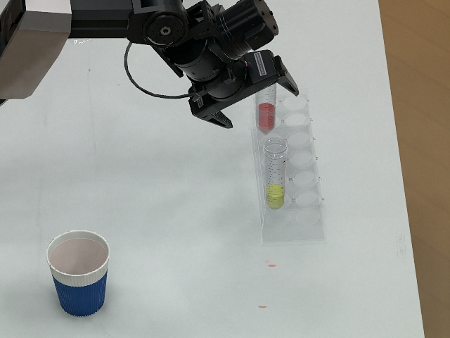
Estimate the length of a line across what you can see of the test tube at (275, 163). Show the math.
Actual size ≈ 6.8 cm
Edge pixels: (275, 136), (275, 188)
Size in pixels = 188 − 136 = 52 px
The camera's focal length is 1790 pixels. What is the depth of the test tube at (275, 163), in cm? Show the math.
Distance from the camera = focal length × actual size ÷ size in pixels = 1790 × 6.8 ÷ 52 = 234.1 cm
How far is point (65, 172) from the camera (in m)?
2.375
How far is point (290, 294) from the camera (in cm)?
220.5
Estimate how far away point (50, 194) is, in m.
2.345
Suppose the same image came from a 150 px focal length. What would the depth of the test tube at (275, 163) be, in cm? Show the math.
Distance from the camera = focal length × actual size ÷ size in pixels = 150 × 6.8 ÷ 52 = 19.6 cm
